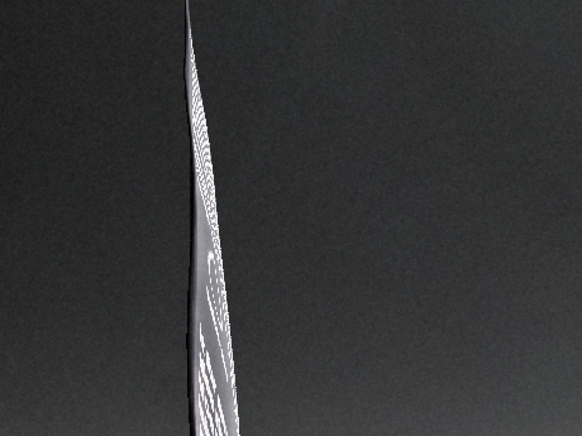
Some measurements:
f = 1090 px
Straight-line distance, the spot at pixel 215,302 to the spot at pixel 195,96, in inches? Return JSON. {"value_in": 2.0}
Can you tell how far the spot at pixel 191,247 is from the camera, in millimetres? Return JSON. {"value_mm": 118}
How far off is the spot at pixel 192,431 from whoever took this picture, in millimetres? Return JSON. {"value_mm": 92}
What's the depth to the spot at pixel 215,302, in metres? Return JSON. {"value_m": 0.138}
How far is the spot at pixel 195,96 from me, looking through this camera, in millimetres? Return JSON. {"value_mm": 178}
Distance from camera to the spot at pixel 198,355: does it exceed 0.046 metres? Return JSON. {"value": true}
